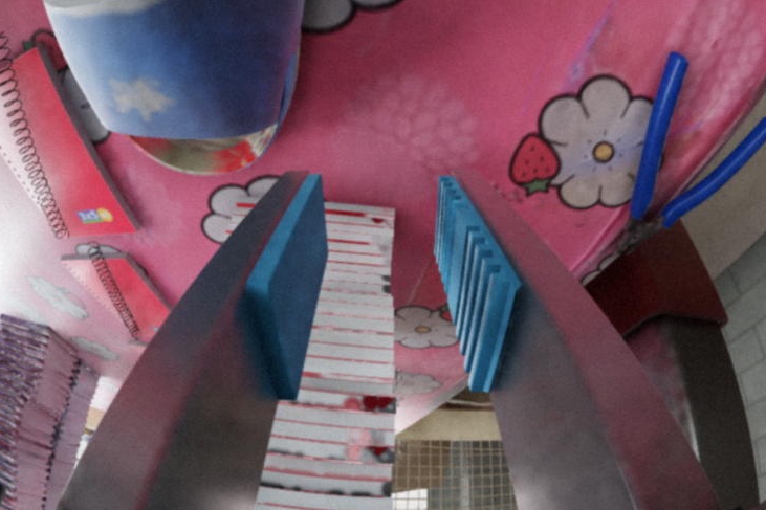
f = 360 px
Q1. Are my fingertips within 10 centimetres of the blue handled cutters?
A1. no

Q2. Would a 6 centimetres advance of the TCP along its approach vector fall short of the surface at x=632, y=322?
A2. yes

Q3. The gripper must shift which way to line up with the surface at x=5, y=202, left or right? Reply in plain English.
A3. Horizontally, the surface at x=5, y=202 is offset from the gripper to the left.

Q4. Along the gripper's pointing direction, how far is the fingertip plane from the surface at x=5, y=202? No need to be exact. Reply in plain English.
A4. The forward offset of the surface at x=5, y=202 from the gripper's fingertips along the tool axis is 9 centimetres.

Q5. How much more must the gripper move forward for its fingers to be level with the surface at x=149, y=339? No need to be exact. Reply in plain English.
A5. Along where the gripper points, the separation between its tips and the surface at x=149, y=339 is 17 centimetres.

Q6. Before grasping the surface at x=632, y=322, should you move the gripper right?
A6. yes

